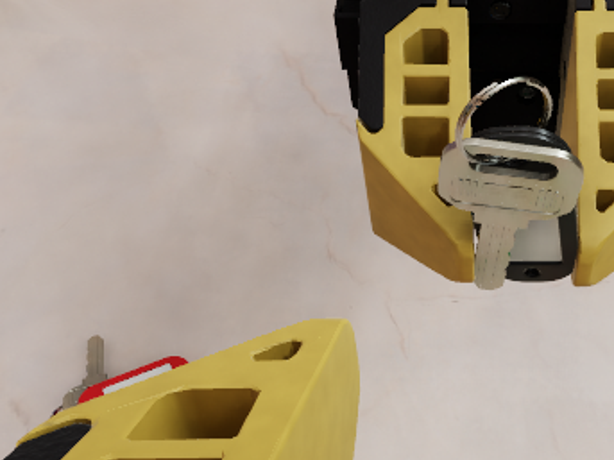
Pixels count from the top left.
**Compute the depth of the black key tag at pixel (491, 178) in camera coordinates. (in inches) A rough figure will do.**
6

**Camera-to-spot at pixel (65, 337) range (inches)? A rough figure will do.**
17

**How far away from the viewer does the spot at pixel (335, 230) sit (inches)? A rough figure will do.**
19

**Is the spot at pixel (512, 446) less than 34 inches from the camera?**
Yes.

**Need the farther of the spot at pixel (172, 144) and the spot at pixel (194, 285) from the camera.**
spot at pixel (172, 144)

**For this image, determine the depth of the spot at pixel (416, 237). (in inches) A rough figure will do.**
7

